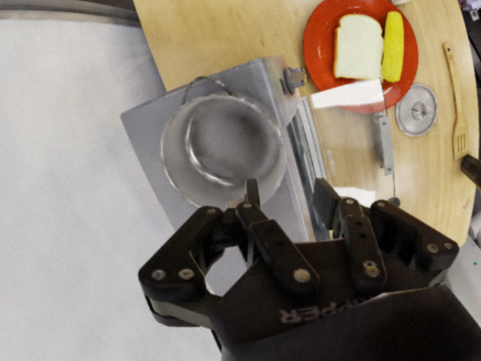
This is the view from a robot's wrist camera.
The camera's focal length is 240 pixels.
Is the closest approach of the TCP's axis to the silver pot at (230, 135) within 0.88 in?
A: No B: Yes
Answer:
A
If the gripper were to line up with the white bread slice, would it shift left or right?
A: right B: left
Answer:
A
Measured only along the gripper's pointing direction, how far away from the fingertips is the silver pot at (230, 135)?
A: 10.1 in B: 6.5 in C: 2.7 in D: 4.1 in
Answer:
D
What's the distance from my viewpoint to the white bread slice?
A: 37.2 in B: 15.9 in C: 24.3 in D: 56.9 in
Answer:
B
How far does the yellow corn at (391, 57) sit from the gripper fingertips?
A: 28.4 in B: 52.5 in C: 96.9 in D: 15.4 in
Answer:
D
How far must I translate sideways so my jaws align with the surface at (21, 178)?
A: 12.3 in left B: 12.3 in right
Answer:
A
